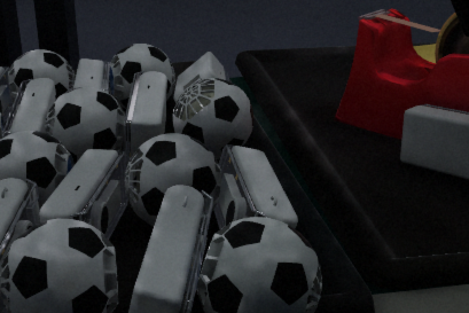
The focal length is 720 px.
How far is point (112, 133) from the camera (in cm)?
54.4
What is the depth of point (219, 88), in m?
0.547
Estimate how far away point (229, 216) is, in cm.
43.3
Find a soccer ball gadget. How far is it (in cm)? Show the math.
Pixel: (54, 288)
Endpoints: (16, 238), (114, 248)
Size in the image = √((114 - 16)² + (248 - 238)²) = 99 px
Actual size ≈ 5.1 cm
Depth = focal length · actual size / size in the image = 720 · 5.1 / 99 = 37.1 cm
